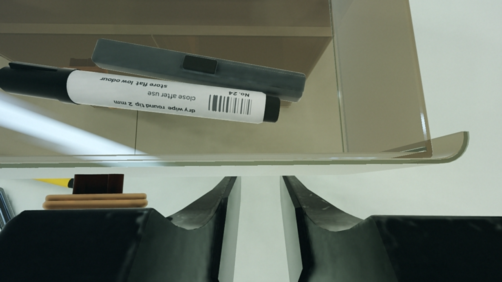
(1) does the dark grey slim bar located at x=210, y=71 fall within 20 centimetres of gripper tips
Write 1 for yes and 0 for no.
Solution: 1
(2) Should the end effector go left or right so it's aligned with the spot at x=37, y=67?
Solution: Left.
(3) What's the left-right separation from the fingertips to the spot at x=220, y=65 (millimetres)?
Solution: Left by 20 millimetres.
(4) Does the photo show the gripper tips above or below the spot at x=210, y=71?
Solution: Below.
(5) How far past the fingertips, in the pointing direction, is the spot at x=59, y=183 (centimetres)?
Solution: 5 centimetres.
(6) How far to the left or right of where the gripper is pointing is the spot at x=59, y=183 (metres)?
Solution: Left by 0.20 metres.
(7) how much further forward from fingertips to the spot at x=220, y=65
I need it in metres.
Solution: 0.02 metres.
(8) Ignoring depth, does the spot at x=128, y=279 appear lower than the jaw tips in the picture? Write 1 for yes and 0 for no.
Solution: 1.
